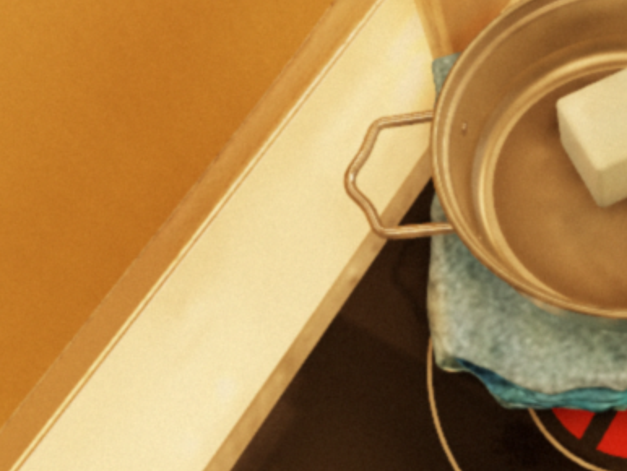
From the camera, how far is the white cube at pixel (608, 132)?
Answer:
10.4 inches
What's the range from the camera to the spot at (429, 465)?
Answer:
10.8 inches
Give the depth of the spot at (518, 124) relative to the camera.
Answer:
11.8 inches
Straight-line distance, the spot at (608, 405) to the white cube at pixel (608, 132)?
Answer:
2.7 inches
